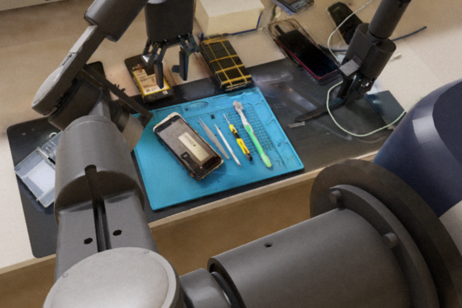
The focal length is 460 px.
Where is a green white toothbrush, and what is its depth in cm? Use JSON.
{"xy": [250, 131], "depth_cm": 100.4}
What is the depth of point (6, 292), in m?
1.493
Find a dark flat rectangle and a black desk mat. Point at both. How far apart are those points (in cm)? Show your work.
Dark flat rectangle: at (388, 111), depth ≈ 107.6 cm
Black desk mat: at (312, 139), depth ≈ 102.2 cm
Offset in the image plane ≈ 20.4 cm
Depth offset = 107.6 − 102.2 = 5.4 cm
Distance = √(offset in the image plane² + depth offset²) = √(20.4² + 5.4²) = 21.1 cm
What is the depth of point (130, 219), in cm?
37.6
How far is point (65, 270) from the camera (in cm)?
33.0
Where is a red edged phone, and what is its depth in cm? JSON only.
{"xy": [304, 57], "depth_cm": 116.1}
